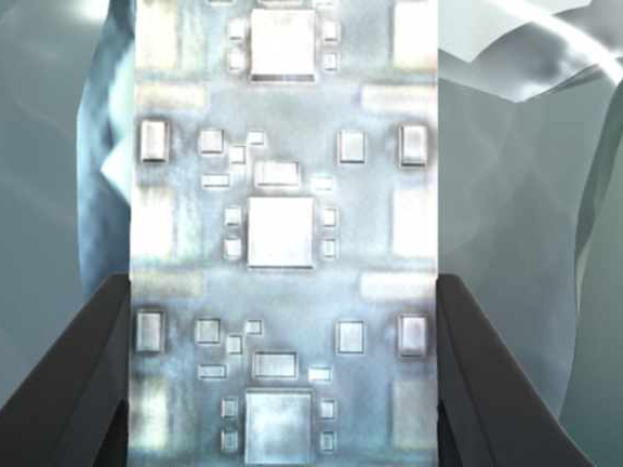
More than 6.8 centimeters between the camera and the spot at pixel column 145, row 69? (yes/no) Answer: yes
More than 25 centimeters between the camera and the spot at pixel column 322, row 245? (yes/no) Answer: no
More than 5 centimeters between the camera and the spot at pixel column 312, row 61? (yes/no) Answer: yes
